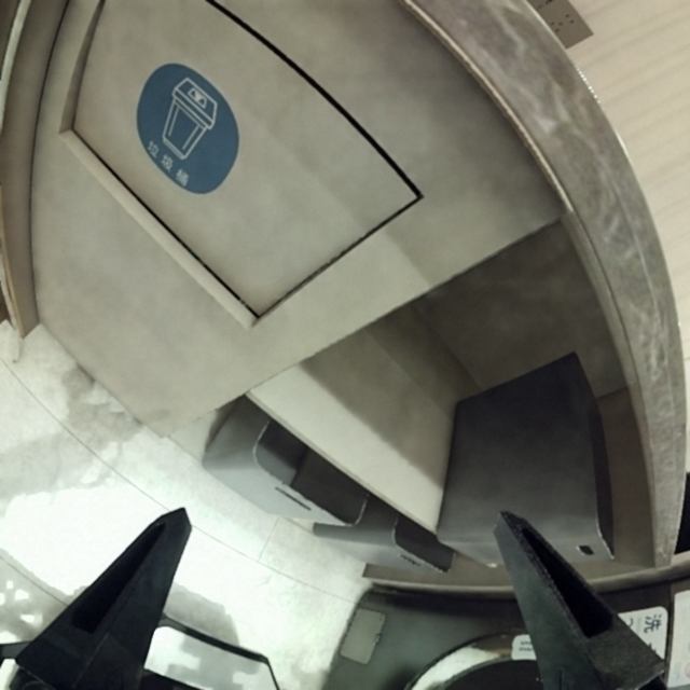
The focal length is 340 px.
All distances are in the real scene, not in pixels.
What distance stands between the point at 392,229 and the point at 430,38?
0.378 feet

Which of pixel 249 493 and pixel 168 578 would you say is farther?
pixel 249 493

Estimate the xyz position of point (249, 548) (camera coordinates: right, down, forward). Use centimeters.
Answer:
(-23.7, 50.6, 72.5)

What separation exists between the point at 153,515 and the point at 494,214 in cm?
80.6

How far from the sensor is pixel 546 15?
295mm

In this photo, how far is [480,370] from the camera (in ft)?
2.763

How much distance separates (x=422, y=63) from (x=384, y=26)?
28 mm

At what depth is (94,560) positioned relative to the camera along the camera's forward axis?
1.549 feet

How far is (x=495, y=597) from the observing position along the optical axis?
28.25 inches

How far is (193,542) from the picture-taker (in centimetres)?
64.1

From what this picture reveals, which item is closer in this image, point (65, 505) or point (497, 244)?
point (497, 244)

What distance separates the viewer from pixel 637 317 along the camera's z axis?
138mm

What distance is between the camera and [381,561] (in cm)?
76.9

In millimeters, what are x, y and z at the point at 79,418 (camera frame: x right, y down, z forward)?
(-573, 159, 571)

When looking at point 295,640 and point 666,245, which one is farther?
point 295,640

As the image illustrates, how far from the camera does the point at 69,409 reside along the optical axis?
0.561 metres

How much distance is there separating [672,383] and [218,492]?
851 mm
